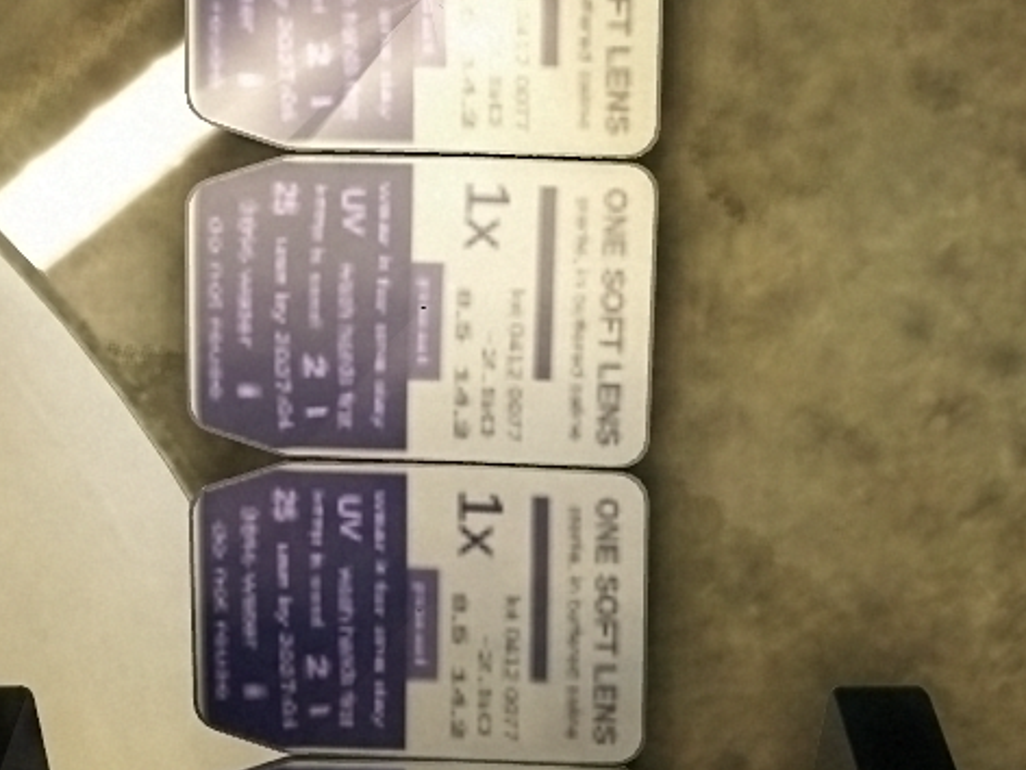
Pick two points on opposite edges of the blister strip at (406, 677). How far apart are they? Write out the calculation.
Real size ≈ 4.4 cm
Edge pixels: (194, 677), (647, 677)
Size in pixels = 647 − 194 = 453 px
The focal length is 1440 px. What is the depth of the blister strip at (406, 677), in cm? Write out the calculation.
Depth = focal length × real size ÷ size in pixels = 1440 × 4.4 ÷ 453 = 14.0 cm
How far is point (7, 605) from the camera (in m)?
0.264
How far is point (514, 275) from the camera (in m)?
0.135
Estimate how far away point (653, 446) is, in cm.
14.6
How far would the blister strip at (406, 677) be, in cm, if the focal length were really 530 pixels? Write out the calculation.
Depth = focal length × real size ÷ size in pixels = 530 × 4.4 ÷ 453 = 5.1 cm
